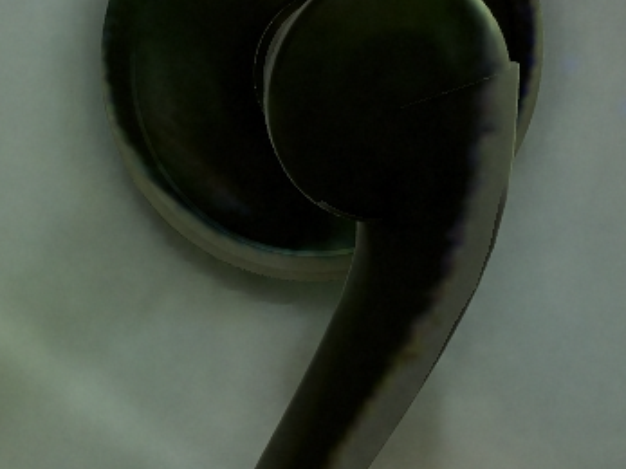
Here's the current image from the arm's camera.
Query: Next: the spot at 307,264 or the spot at 423,177, which is closer to the camera? Tell me briefly.
Result: Closer: the spot at 423,177
Query: Distance of the spot at 603,110 from the lens? Tell me briefly.
Result: Maybe 0.150 m.
Query: i need the depth for the spot at 590,165
Tell me briefly.
Result: 0.152 m, roughly.
Query: Estimate depth: the spot at 201,91. Tell me briefly.
Result: 0.136 m from the camera.
Query: Tell me which of the spot at 489,275 and the spot at 280,147 is more distant from the lens. Answer in a sentence.
Result: It's the spot at 489,275.
Query: What is the direct line distance between the spot at 423,177 and the spot at 280,147? Tell me briefly.
Result: Approximately 0.015 m.
